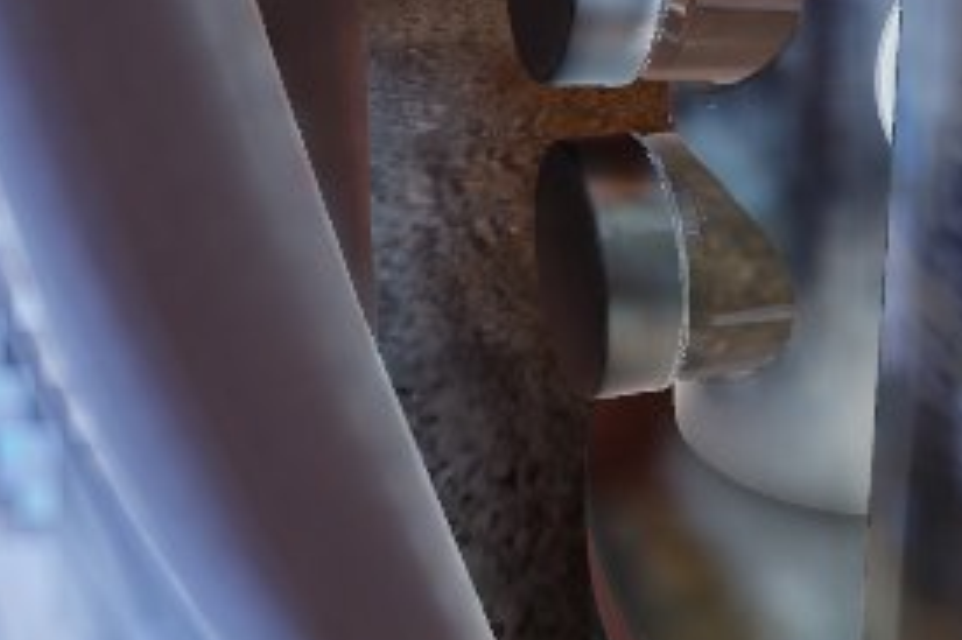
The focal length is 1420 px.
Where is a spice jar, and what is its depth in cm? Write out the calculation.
Position in the image: (652, 267)
Opposite edges: (632, 133), (685, 380)
Apparent size = √((685 − 632)² + (380 − 133)²) = 253 px
Real size ≈ 4.3 cm
Depth = focal length × real size ÷ apparent size = 1420 × 4.3 ÷ 253 = 24.1 cm
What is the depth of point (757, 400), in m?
0.24
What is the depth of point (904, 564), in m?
0.19
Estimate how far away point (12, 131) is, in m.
0.10
